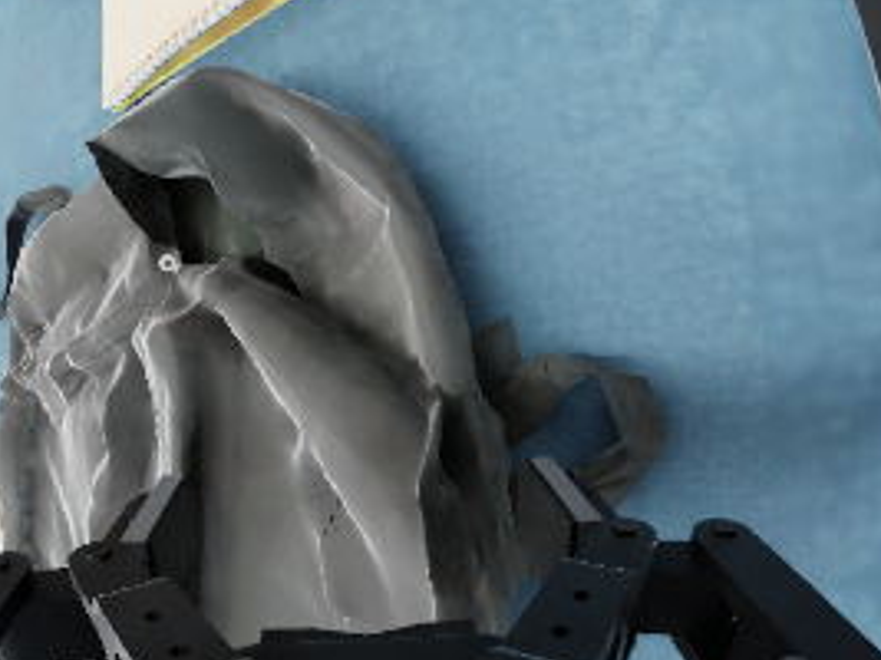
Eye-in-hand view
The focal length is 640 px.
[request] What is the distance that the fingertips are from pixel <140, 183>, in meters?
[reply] 0.217 m
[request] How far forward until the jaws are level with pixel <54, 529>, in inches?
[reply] 9.6 in
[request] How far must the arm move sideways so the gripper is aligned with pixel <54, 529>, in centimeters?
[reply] 21.4 cm to the left
